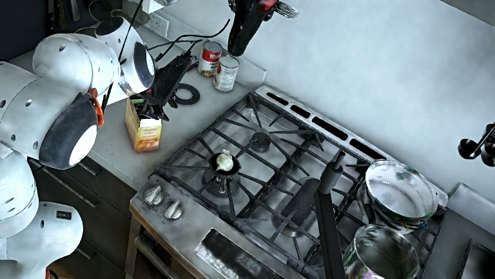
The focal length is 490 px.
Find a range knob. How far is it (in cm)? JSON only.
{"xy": [155, 196], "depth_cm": 133.8}
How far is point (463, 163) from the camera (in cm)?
154.2
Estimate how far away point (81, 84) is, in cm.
75.4
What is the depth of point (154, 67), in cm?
112.4
